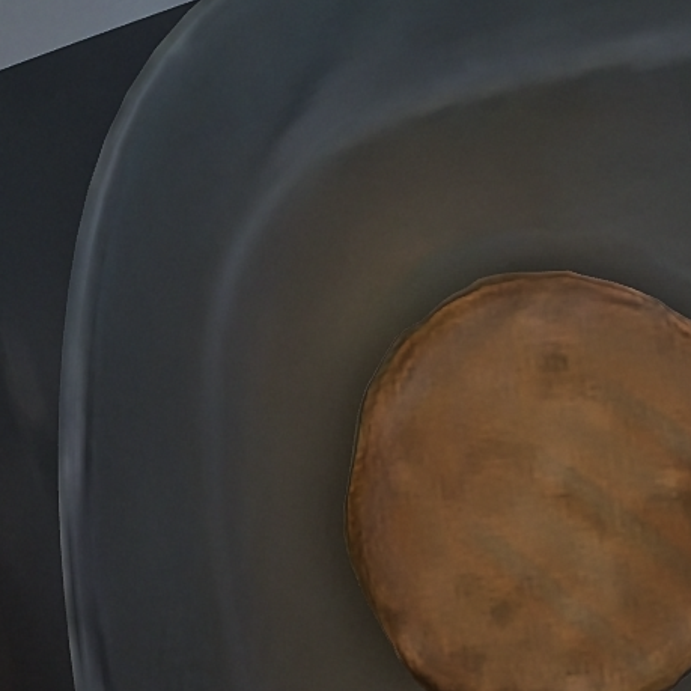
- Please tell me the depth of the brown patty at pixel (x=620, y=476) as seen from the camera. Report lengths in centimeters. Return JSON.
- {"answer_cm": 19.8}
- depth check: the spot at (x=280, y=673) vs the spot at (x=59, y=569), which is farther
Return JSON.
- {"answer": "spot at (x=59, y=569)"}
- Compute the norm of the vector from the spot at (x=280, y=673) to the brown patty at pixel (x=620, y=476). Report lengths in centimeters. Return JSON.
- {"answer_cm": 7.5}
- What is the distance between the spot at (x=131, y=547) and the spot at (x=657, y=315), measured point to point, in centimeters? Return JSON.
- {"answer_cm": 10.5}
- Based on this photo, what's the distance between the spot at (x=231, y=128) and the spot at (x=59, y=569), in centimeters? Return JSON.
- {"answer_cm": 11.0}
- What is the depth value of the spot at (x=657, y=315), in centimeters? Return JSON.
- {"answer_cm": 20.3}
